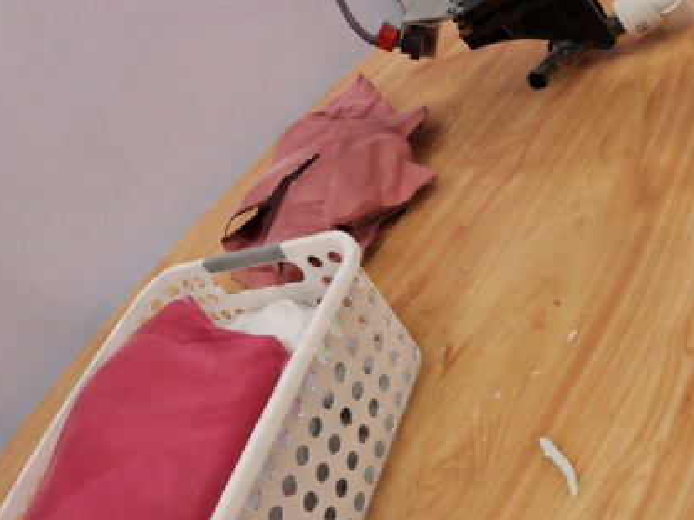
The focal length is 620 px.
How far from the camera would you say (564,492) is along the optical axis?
23.2 cm

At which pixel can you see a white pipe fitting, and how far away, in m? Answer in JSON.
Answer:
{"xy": [678, 12], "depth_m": 0.407}

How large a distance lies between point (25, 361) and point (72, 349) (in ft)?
0.20

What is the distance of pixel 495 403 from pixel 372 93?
48.6 cm

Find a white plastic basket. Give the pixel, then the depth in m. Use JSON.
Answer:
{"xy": [401, 366], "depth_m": 0.322}

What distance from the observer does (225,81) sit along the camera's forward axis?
0.79m

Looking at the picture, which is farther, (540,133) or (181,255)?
(181,255)

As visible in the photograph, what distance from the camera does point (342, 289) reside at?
11.23 inches

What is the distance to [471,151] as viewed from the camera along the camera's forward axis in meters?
0.48

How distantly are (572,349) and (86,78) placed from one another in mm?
640

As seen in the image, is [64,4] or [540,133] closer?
[540,133]

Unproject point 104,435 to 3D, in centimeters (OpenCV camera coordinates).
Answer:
(-11.7, 8.3, 27.4)

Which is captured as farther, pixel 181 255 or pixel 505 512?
pixel 181 255

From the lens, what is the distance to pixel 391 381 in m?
0.31

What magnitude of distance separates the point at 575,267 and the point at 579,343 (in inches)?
2.13

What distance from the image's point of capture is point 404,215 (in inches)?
18.62

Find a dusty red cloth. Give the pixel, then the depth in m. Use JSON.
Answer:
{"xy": [364, 182], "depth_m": 0.473}

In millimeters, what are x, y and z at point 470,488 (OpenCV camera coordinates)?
(50, 104, 263)

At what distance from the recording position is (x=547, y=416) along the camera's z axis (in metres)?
0.27

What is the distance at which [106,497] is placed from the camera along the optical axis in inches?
9.90
